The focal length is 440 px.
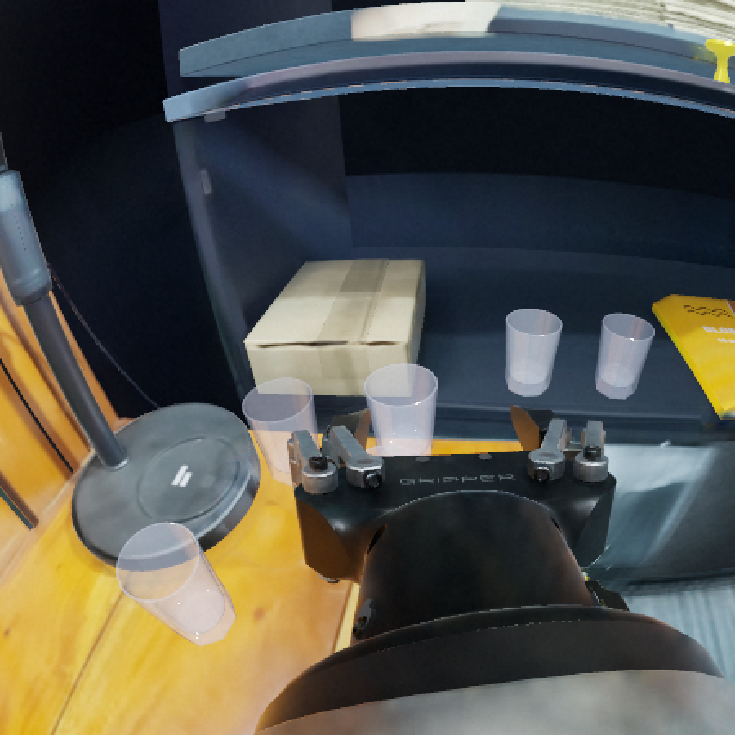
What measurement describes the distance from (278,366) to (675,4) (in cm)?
45.3

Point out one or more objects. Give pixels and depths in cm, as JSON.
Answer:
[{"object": "black round stand", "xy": [190, 477], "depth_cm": 30.3}]

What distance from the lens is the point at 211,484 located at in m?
0.30

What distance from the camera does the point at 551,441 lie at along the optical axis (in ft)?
0.41

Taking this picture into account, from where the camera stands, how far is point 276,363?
16.22 inches

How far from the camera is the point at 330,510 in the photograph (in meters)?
0.11

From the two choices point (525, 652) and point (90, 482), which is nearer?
point (525, 652)

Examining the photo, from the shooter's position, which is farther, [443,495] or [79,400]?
[79,400]

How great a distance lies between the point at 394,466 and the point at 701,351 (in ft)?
1.43

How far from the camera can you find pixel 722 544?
1.479ft

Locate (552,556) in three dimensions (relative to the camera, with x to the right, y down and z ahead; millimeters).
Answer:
(32, 33, 67)

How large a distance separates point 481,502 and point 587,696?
59mm

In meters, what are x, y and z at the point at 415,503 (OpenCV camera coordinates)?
(0.010, 0.029, 0.091)

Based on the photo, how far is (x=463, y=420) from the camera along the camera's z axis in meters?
0.41

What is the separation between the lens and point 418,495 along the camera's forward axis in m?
0.11

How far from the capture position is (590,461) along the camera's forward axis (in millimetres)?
108

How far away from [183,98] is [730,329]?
0.61 m

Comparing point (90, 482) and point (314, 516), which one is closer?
point (314, 516)
